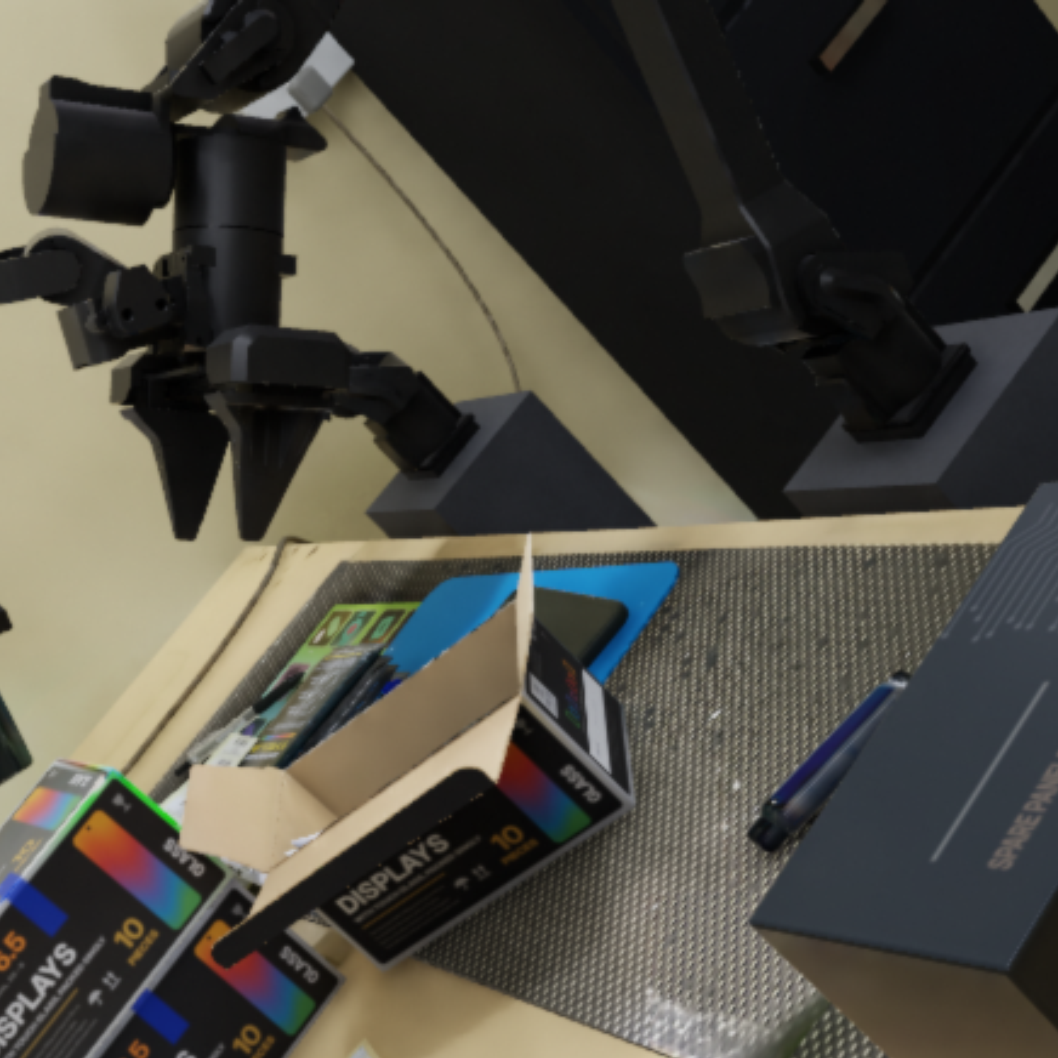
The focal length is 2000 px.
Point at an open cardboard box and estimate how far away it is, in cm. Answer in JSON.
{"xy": [576, 743], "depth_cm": 108.6}
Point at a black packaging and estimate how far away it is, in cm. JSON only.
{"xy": [319, 687], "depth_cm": 140.9}
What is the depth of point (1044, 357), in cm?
114.9
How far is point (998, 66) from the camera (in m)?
2.22
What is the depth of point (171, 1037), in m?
1.16
